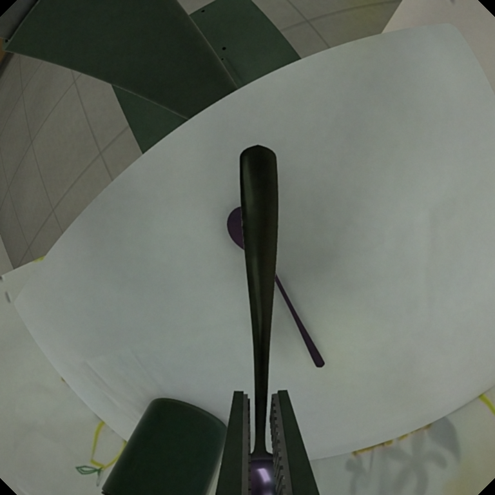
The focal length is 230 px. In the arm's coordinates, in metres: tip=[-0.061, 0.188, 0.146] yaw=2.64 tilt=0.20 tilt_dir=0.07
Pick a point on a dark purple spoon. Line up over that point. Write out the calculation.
Dark purple spoon: pixel (312, 348)
Spot straight below the gripper: (277, 291)
Offset right in the image ≈ 0.044 m
Offset up in the image ≈ -0.066 m
Image right, in the arm's axes = (cos(yaw), sin(yaw)) = (cos(2.64), sin(2.64)) = (-0.877, 0.481)
Image up, in the arm's axes = (-sin(yaw), cos(yaw)) = (-0.481, -0.877)
Move = offset right × image right + offset up × image up = 0.044 × (-0.877, 0.481) + (-0.066) × (-0.481, -0.877) = (-0.007, 0.079) m
New position = tip + move = (-0.061, 0.188) + (-0.007, 0.079) = (-0.068, 0.267) m
Distance to move = √((-0.007)² + 0.079²) = 0.079 m
Lined up to begin with (within 0.02 m)? 0.079 ≥ 0.02, so no
